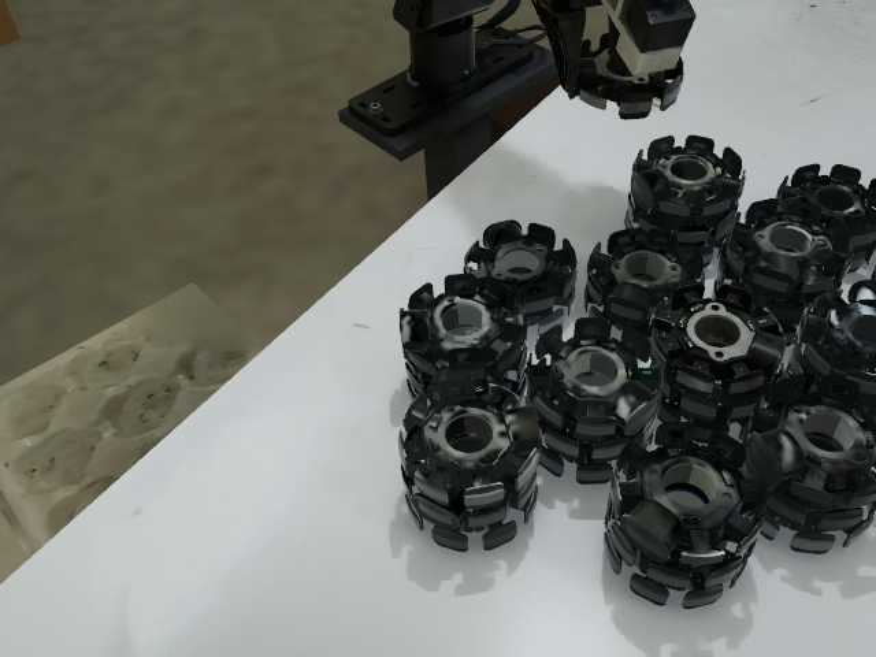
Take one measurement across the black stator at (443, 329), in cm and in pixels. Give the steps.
True span ≈ 8.4 cm
Edge pixels: (399, 329), (526, 329)
Span in pixels = 526 - 399 = 127 px
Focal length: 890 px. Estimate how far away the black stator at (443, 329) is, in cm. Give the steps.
Depth = focal length · true span / span in pixels = 890 · 8.4 / 127 = 58.9 cm
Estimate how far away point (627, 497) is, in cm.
49.9
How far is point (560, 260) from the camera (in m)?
0.672
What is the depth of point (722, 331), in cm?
59.3
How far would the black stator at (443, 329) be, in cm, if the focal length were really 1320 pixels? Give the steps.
Depth = focal length · true span / span in pixels = 1320 · 8.4 / 127 = 87.3 cm
